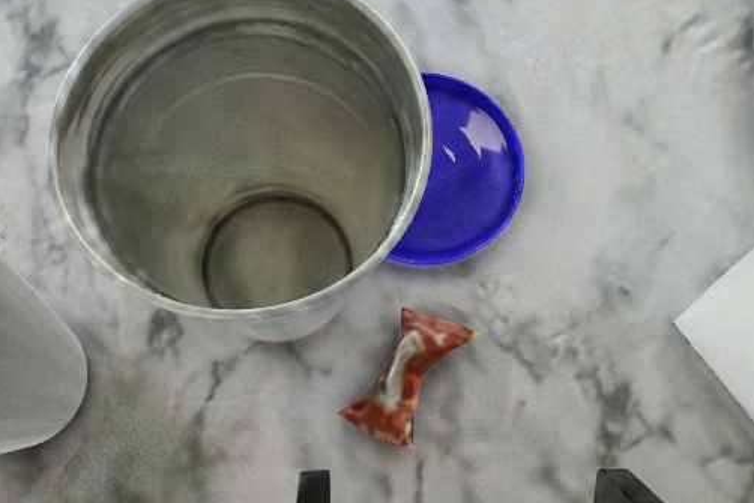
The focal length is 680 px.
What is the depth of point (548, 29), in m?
0.31
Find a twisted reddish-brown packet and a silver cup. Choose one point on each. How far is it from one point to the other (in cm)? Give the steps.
Twisted reddish-brown packet: at (392, 404), depth ≈ 26.7 cm
Silver cup: at (202, 189), depth ≈ 26.7 cm
Offset in the image plane ≈ 11.3 cm
Depth offset = 26.7 - 26.7 = 0.0 cm
Straight-line distance = sqrt(offset in the image plane^2 + depth offset^2) = sqrt(11.3^2 + 0.0^2) = 11.3 cm
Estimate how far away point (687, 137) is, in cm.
30.6
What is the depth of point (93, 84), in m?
0.19
